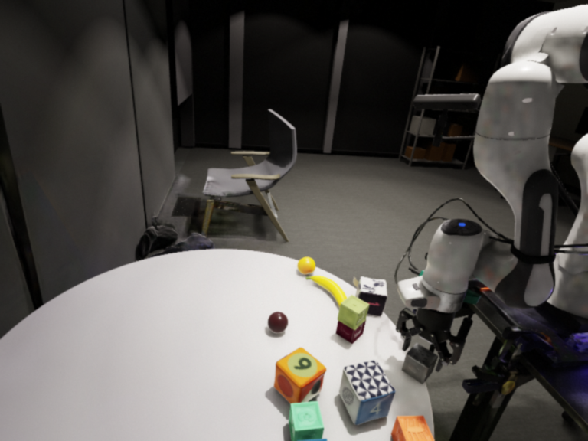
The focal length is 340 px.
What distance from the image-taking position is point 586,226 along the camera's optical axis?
732 mm

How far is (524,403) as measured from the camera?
1.656 metres

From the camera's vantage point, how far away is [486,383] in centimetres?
74.4

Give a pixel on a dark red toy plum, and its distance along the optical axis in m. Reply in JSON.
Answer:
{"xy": [276, 324], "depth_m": 0.873}

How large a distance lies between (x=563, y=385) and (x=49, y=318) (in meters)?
1.158

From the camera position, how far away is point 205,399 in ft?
2.329

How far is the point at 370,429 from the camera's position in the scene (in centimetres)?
68.2

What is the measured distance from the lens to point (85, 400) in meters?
0.684

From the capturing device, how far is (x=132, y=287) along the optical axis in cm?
101.4

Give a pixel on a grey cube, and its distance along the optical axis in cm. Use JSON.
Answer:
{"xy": [421, 369], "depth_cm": 78.6}

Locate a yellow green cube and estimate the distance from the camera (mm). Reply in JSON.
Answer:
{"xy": [351, 308], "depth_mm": 851}

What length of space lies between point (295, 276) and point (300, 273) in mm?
27

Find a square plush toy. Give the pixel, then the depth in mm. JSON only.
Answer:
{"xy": [357, 380], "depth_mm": 687}

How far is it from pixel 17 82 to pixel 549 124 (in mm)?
1316

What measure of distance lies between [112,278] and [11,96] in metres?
0.583

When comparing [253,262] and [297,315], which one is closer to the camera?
[297,315]

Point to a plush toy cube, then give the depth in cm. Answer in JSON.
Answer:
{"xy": [373, 295], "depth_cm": 96.6}

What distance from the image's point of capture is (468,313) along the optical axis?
0.931m

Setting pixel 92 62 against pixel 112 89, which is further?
pixel 112 89

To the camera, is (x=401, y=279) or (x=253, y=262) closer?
(x=253, y=262)

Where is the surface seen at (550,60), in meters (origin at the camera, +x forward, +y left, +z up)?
(0.532, -0.397, 0.249)

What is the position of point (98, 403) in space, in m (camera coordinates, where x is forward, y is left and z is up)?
(0.680, 0.388, -0.363)
